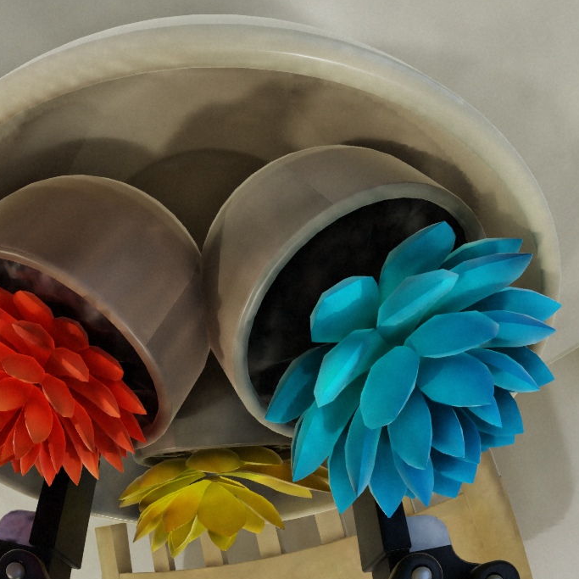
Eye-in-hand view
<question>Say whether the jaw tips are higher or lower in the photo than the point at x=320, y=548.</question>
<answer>higher</answer>
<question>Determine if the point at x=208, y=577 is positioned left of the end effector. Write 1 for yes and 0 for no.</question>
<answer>1</answer>
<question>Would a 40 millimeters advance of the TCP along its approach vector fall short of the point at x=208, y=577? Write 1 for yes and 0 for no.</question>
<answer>0</answer>
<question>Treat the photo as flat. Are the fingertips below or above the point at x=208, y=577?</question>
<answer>above</answer>
